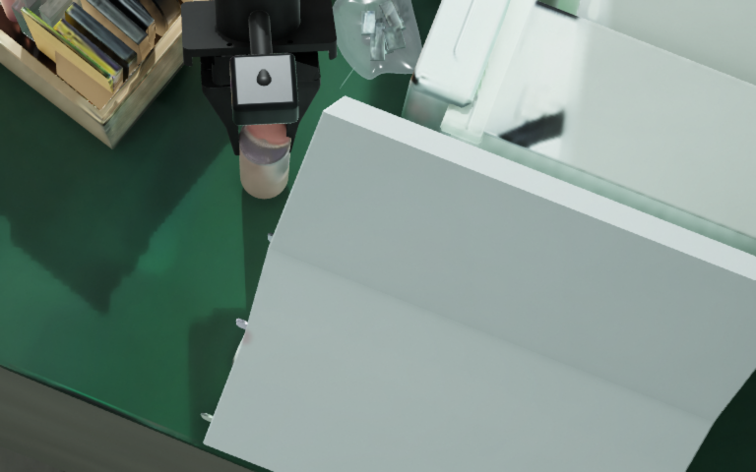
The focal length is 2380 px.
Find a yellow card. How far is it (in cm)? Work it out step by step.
Pixel: (35, 25)
Edge pixels: (26, 23), (113, 92)
Size in the image = sqrt((113 - 26)**2 + (92 - 23)**2) = 111 px
Actual size ~ 8.0 cm
Depth = focal length * actual size / size in the image = 2380 * 8.0 / 111 = 171.5 cm
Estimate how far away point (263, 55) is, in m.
1.52
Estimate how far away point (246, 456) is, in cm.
167.9
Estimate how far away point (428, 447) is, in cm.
162.1
